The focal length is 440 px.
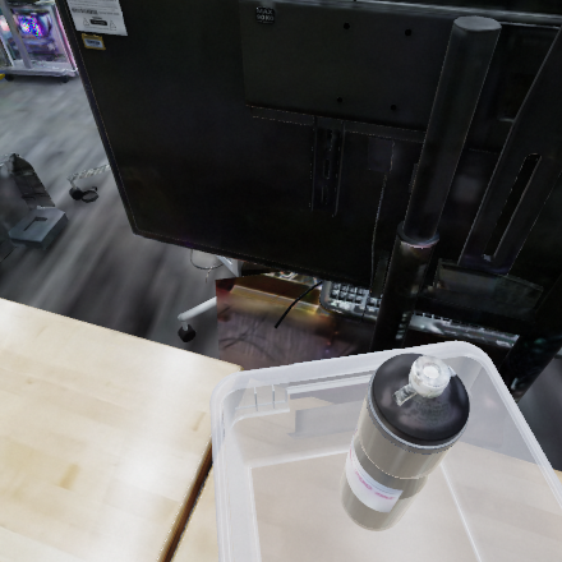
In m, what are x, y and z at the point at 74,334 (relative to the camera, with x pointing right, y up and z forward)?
(-0.295, -0.077, 0.635)

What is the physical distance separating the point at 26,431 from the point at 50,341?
5.09 inches

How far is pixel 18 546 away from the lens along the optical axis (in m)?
0.462

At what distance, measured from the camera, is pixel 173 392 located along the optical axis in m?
0.574

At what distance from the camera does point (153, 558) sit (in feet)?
1.490

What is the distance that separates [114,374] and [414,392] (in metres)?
0.433

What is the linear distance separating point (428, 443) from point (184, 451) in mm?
326

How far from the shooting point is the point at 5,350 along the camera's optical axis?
616mm

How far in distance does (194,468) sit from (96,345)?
0.230 m

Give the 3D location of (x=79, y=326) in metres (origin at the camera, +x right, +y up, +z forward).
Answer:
(-0.292, -0.067, 0.643)

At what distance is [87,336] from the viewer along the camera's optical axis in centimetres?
63.2

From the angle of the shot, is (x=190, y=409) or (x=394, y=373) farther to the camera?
(x=190, y=409)

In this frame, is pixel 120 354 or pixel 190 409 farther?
pixel 120 354

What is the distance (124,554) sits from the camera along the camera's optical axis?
45.6 cm

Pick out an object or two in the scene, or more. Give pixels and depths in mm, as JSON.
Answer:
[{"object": "grey water bottle", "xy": [374, 500], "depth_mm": 392}]

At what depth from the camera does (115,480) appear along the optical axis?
19.82 inches

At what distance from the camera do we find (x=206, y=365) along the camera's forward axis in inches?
23.64
